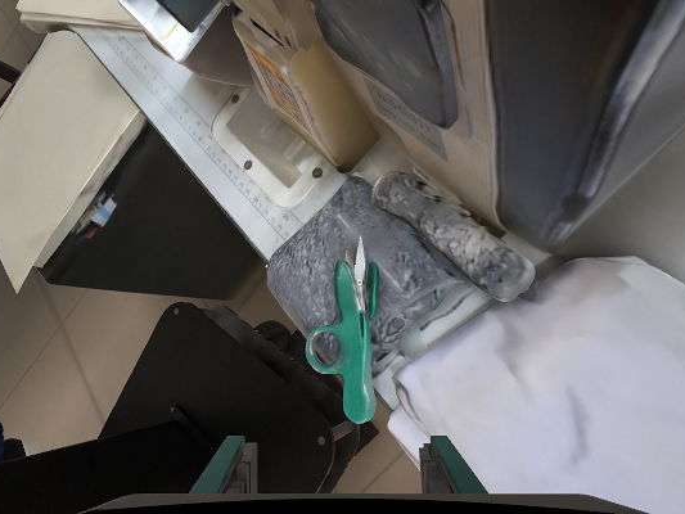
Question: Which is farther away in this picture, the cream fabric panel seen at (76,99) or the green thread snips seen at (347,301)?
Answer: The cream fabric panel

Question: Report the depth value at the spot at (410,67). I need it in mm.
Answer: 132 mm

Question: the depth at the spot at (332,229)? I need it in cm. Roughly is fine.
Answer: 28 cm

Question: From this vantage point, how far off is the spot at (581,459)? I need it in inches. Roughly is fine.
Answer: 8 in

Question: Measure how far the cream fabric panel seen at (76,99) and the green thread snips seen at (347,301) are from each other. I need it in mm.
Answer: 736 mm

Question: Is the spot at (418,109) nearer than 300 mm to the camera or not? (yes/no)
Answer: Yes

